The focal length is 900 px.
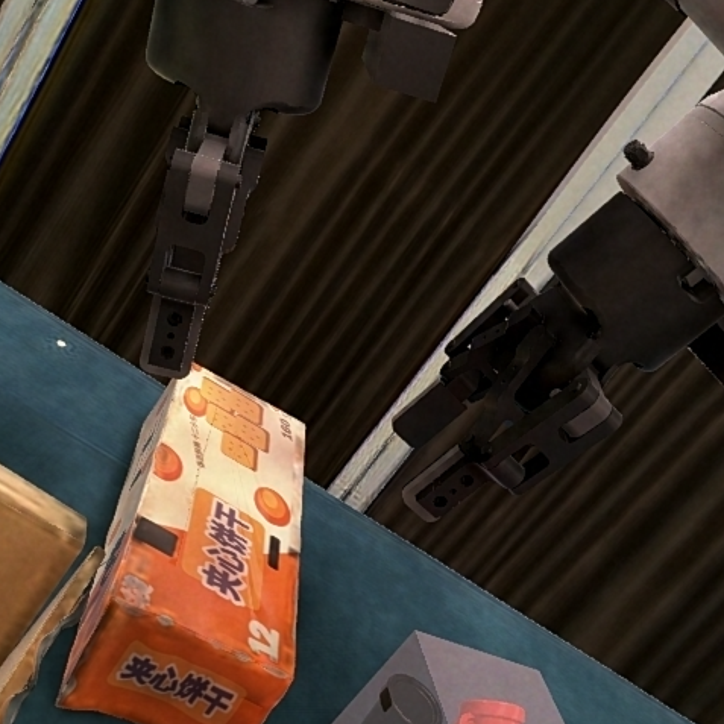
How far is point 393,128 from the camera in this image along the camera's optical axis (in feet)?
2.83

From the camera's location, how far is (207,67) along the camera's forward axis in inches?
13.36

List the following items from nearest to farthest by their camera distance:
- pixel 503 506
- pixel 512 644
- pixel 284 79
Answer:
1. pixel 284 79
2. pixel 512 644
3. pixel 503 506

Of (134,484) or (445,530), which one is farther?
(445,530)

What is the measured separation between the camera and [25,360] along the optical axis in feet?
1.77

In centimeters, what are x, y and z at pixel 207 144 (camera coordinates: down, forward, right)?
(-8.4, 34.4, -6.0)

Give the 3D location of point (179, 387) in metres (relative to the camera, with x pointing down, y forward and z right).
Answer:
(0.015, 0.513, -0.104)

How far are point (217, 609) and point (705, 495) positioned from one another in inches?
24.12

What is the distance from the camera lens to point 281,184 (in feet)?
2.83

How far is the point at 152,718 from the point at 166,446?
133mm

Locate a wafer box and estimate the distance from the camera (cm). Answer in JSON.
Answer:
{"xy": [213, 585], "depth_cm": 39.3}

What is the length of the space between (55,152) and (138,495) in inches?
16.05

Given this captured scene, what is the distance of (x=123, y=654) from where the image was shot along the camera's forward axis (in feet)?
1.19

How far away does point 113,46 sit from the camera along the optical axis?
689mm

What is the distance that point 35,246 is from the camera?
0.78 meters

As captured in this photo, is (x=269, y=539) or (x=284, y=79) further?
(x=269, y=539)

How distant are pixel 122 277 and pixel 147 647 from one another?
54.9 cm

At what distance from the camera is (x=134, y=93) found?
725mm
